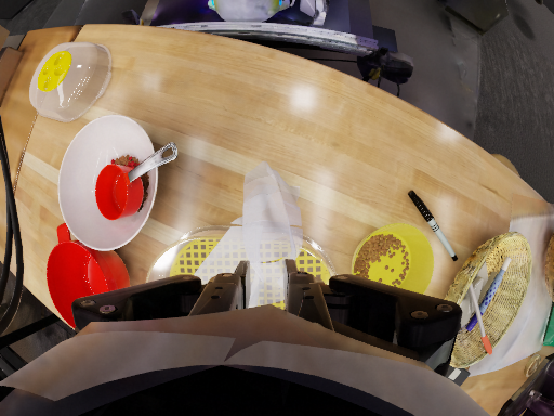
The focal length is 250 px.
The gripper is lined up with the clear lid @ (88, 76) once it moves 12.3 in left and 10.4 in up.
In the camera picture, the vertical way to aim at the white bowl @ (102, 132) is up.
The lateral correction needed for the point at (64, 254) is to the left.
The side offset from the fingertips to the red measuring cup @ (124, 186) works out to 8.1 in left.
The axial distance from the jaws to the yellow bowl @ (422, 248) is 5.9 in.
